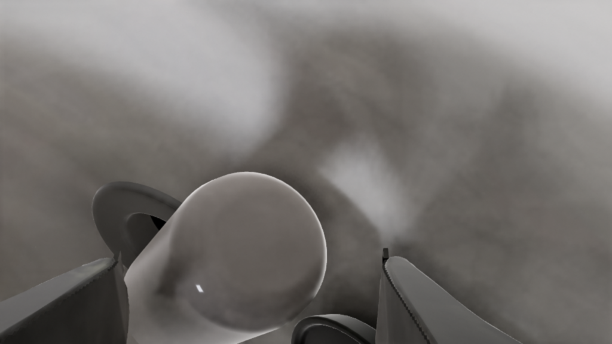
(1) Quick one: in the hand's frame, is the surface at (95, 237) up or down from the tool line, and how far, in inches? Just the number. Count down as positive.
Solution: 1.1
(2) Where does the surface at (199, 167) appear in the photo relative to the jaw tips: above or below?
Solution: above
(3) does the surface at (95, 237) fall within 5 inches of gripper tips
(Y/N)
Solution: Y
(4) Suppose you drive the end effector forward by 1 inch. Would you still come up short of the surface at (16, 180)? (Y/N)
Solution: Y
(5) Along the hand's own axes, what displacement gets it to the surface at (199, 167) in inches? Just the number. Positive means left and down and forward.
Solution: 0.5, -0.5, 1.0
